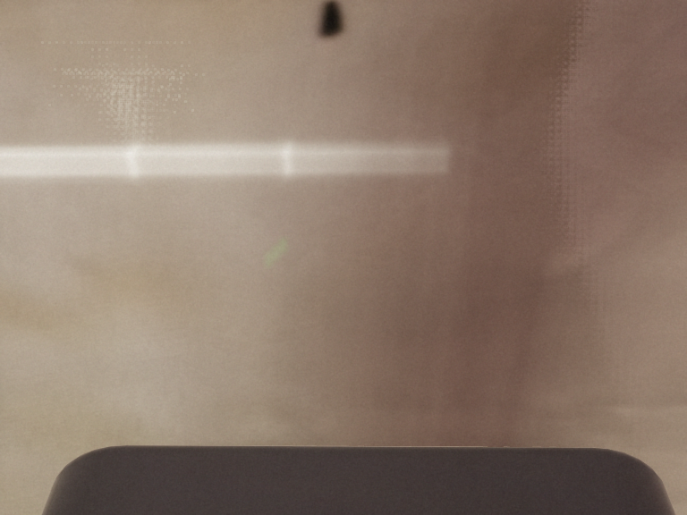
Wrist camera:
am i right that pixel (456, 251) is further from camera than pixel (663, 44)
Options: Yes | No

Yes

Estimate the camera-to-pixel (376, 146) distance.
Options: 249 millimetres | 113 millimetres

113 millimetres

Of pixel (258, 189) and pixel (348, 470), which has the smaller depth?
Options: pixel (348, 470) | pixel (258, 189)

pixel (348, 470)

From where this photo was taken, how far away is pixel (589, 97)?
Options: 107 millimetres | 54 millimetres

107 millimetres

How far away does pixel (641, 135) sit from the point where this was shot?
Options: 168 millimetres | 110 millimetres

110 millimetres

